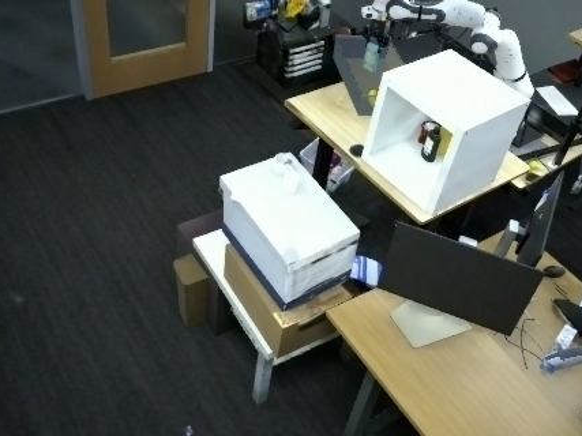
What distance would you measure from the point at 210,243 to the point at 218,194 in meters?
0.950

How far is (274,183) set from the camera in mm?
2541

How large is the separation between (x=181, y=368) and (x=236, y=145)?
5.708 ft

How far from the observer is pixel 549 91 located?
11.388 ft

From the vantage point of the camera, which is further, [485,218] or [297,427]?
[485,218]

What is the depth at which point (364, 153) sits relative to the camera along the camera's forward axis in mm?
2645

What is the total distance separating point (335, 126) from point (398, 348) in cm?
102.6

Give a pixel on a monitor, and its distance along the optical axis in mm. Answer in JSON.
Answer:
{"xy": [534, 248], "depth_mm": 2195}

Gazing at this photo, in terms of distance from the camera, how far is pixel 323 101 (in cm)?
294.2

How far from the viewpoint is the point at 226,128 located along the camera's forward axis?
4.392 meters

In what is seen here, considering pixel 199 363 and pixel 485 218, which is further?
pixel 485 218

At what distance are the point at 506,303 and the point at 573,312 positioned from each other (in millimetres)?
494

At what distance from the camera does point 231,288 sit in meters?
2.827

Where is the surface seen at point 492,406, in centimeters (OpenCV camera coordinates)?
(70.7, 66.1, 221.6)

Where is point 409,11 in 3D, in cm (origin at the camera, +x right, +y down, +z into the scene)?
(51.6, -89.9, 275.8)

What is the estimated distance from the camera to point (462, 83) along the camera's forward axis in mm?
2403

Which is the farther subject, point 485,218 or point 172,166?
point 172,166

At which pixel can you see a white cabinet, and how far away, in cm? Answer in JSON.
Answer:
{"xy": [458, 89], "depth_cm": 237.2}

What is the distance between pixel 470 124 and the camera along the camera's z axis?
7.262ft
